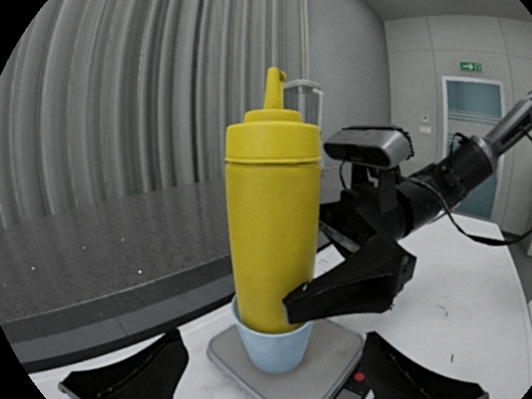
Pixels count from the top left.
Centering the tool tip on pixel (85,272) calls for a sideways translation of 11.3 inches to the left.
The forward offset of the yellow squeeze bottle cap at (278,130) from the gripper's fingertips along the gripper's axis is 0.9 inches.
Measured left/right from the fingertips, the light blue cup at (259,349) sits 0.6 inches to the left.
The light blue cup at (259,349) lies at roughly 5.8 inches from the camera.
Aiming the tool tip at the yellow squeeze bottle cap at (278,130) without moving forward requires 0.1 inches to the right and 4.5 inches up.
I can touch pixel (288,158) with my fingertips by moving 0.3 inches to the right, 3.9 inches up and 1.0 inches forward.
